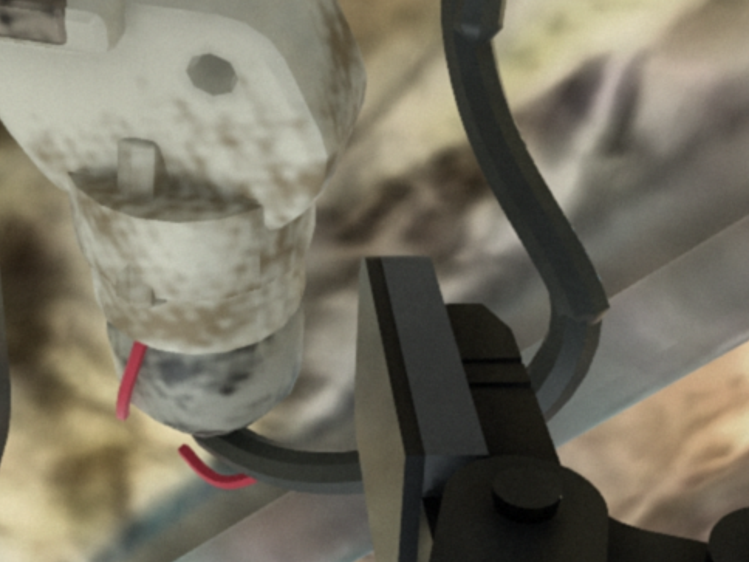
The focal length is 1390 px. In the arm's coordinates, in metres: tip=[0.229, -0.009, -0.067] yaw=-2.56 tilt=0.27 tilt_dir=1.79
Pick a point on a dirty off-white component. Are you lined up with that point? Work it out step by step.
Dirty off-white component: at (243, 59)
Where the gripper would land: (212, 178)
Gap right in the image ≈ 0.003 m
Gap up in the image ≈ 0.018 m
Image right, in the arm's axes = (cos(yaw), sin(yaw)) = (cos(-2.56), sin(-2.56)) = (-0.836, -0.549)
Image up, in the arm's axes = (-sin(yaw), cos(yaw)) = (0.549, -0.836)
Move = gap right × image right + gap up × image up = 0.003 × (-0.836, -0.549) + 0.018 × (0.549, -0.836) = (0.007, -0.017) m
Target = tip + move = (0.229, -0.009) + (0.007, -0.017) = (0.236, -0.026) m
Distance to move = √(0.007² + (-0.017)²) = 0.018 m
Lined up (within 0.02 m)? 0.018 < 0.02, so yes
